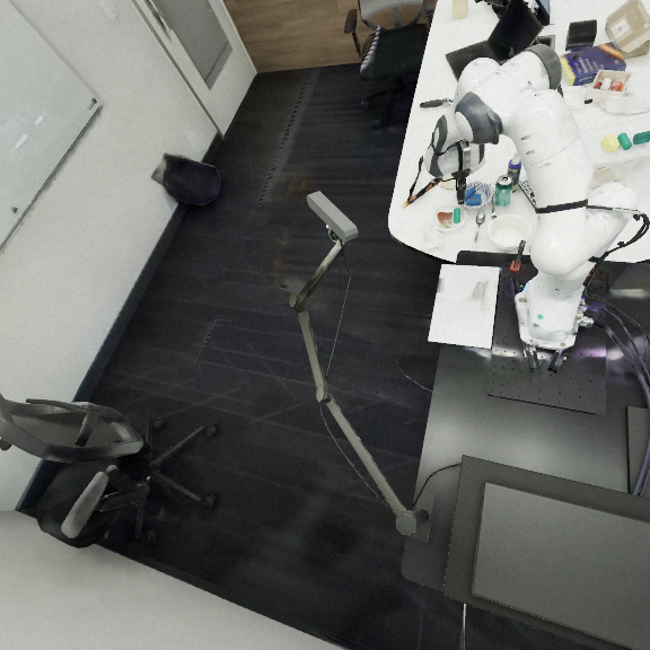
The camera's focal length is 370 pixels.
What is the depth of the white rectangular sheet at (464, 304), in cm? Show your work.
Real span ≈ 19.0 cm
Endpoints: (435, 301), (495, 308)
Apparent span = √((495 − 435)² + (308 − 301)²) = 60 px
Depth = focal length × real span ÷ apparent span = 370 × 19.0 ÷ 60 = 117.2 cm
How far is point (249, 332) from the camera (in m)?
2.464
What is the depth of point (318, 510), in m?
1.897
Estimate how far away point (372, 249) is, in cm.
251.4
